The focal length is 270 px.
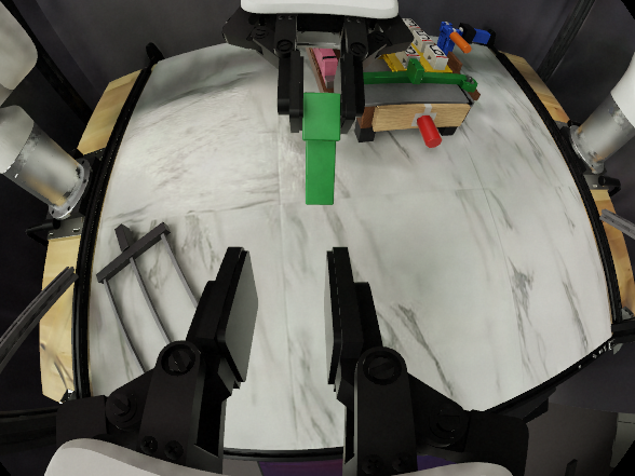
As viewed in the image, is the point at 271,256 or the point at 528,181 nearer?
the point at 271,256

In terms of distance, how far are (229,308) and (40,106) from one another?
75.7 centimetres

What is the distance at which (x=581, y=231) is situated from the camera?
0.322 m

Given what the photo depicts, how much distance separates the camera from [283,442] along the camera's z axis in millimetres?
244

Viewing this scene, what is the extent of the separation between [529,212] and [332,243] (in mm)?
329

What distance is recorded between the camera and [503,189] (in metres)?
0.348

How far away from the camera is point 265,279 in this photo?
0.310 m

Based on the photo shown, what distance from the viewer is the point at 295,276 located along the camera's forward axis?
1.019 ft

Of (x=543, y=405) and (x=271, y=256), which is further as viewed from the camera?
(x=543, y=405)

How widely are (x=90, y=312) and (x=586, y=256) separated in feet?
2.742

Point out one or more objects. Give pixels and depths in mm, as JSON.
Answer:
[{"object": "tile", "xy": [431, 55], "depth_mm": 298}, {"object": "knob", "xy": [433, 139], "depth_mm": 299}, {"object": "small green block", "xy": [320, 167], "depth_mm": 140}, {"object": "drawer", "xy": [397, 116], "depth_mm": 307}, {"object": "long green bar", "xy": [441, 78], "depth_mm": 302}, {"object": "box", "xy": [394, 90], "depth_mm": 304}]

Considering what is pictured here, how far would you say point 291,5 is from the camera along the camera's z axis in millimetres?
112

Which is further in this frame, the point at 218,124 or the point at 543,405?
the point at 543,405

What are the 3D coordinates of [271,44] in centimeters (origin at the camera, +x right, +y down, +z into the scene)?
(-2.6, -11.1, 12.4)

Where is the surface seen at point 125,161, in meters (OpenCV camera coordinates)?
(-0.344, -0.136, 0.378)

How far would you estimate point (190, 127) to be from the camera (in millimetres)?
395

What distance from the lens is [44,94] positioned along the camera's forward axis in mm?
328

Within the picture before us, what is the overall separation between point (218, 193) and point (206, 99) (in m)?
0.217
